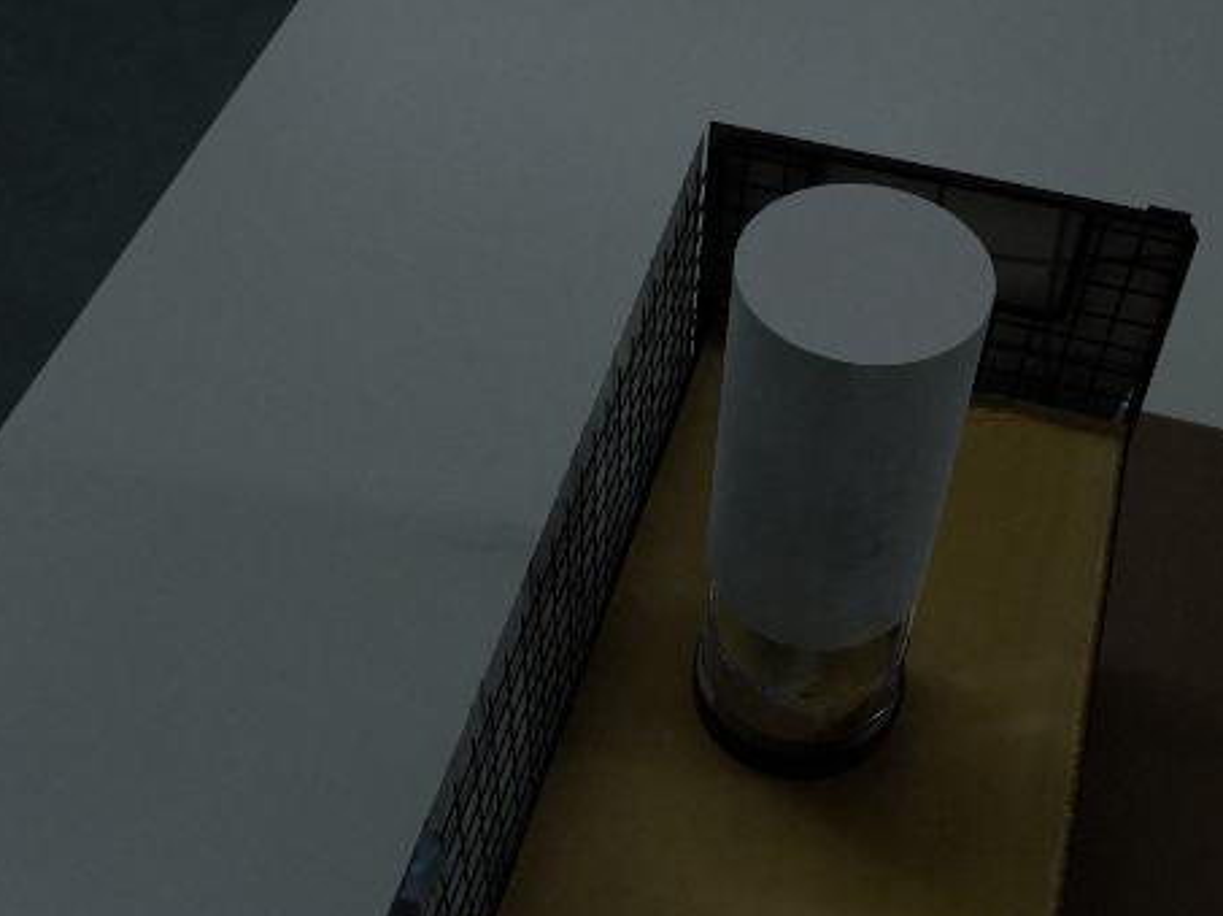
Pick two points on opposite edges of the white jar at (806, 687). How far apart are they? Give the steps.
Physical size ≈ 6.4 cm
Edges: (691, 675), (903, 698)
Size in the image = sqrt((903 - 691)^2 + (698 - 675)^2) = 213 px
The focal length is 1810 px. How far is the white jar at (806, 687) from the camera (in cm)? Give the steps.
Distance from the camera = focal length * physical size / size in the image = 1810 * 6.4 / 213 = 54.4 cm
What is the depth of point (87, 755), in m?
0.718
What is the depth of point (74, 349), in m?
0.866
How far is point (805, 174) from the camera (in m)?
0.614
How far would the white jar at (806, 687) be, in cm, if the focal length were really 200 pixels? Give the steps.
Distance from the camera = focal length * physical size / size in the image = 200 * 6.4 / 213 = 6.0 cm
